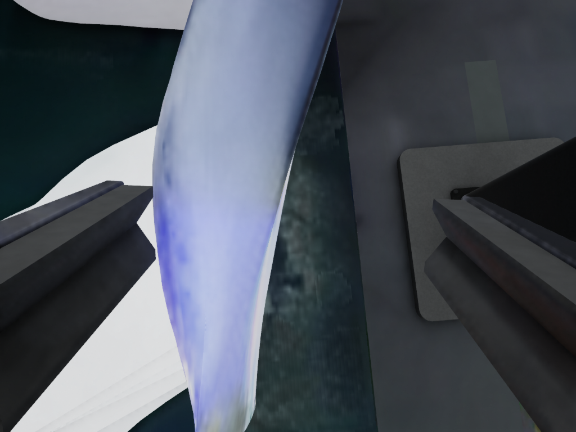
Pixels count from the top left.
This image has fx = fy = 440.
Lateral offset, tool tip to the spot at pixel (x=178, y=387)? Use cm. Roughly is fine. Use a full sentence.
The lateral offset of the spot at pixel (x=178, y=387) from the gripper fingertips is 8 centimeters left.
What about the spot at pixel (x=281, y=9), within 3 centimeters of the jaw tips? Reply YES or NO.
NO.
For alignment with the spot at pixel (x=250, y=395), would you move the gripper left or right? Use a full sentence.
For alignment with the spot at pixel (x=250, y=395), the direction of travel is left.
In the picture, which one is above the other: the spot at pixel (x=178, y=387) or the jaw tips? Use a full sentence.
In the picture, the jaw tips are above the spot at pixel (x=178, y=387).
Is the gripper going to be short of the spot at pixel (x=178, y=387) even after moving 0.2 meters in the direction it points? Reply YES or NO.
NO.
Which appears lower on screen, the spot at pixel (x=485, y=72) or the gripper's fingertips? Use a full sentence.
In the shot, the gripper's fingertips appear lower than the spot at pixel (x=485, y=72).
